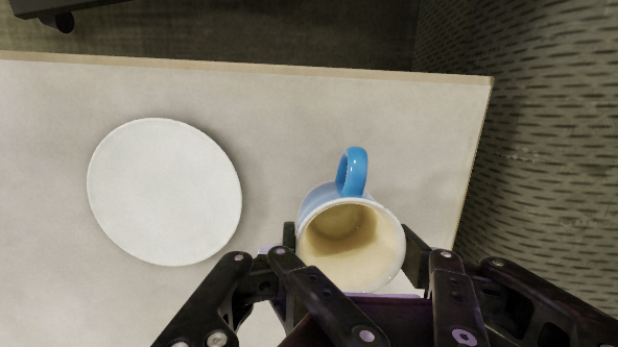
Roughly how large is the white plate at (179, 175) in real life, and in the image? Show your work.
True size ≈ 14.0 cm
Edge pixels: (107, 135), (221, 248)
Apparent size = sqrt((221 - 107)^2 + (248 - 135)^2) = 161 px
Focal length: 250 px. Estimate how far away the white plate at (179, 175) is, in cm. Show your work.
Depth = focal length * true size / apparent size = 250 * 14.0 / 161 = 21.7 cm
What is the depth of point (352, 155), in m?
0.14
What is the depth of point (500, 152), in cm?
28.6
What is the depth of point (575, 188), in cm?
24.9
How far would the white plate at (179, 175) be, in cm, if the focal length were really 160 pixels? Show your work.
Depth = focal length * true size / apparent size = 160 * 14.0 / 161 = 13.9 cm
